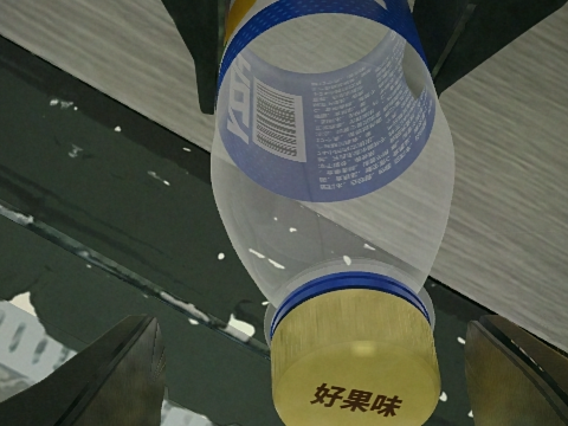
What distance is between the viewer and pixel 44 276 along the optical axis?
38.5cm

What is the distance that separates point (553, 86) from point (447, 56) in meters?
0.14

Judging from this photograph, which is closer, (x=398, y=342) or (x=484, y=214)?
(x=398, y=342)

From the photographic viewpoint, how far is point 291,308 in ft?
0.50

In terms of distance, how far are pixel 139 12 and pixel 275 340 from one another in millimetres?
234

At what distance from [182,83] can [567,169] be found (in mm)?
166

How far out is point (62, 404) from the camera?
4.08 inches

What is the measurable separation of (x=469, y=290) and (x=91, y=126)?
0.591ft

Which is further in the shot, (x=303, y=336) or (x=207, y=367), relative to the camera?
(x=207, y=367)

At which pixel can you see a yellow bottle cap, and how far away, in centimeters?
(391, 375), 14.3 centimeters

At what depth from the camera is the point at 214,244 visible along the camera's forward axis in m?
0.38

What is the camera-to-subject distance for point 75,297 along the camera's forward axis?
15.21 inches

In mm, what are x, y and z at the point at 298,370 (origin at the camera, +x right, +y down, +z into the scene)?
(2, 27, 142)

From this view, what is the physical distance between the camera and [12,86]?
1.196 feet

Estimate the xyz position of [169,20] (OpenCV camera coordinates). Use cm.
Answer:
(-4.7, -8.0, 35.2)

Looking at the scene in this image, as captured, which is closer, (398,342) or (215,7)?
(398,342)

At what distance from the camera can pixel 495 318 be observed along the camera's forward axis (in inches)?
5.55

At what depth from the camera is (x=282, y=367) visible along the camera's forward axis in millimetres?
144
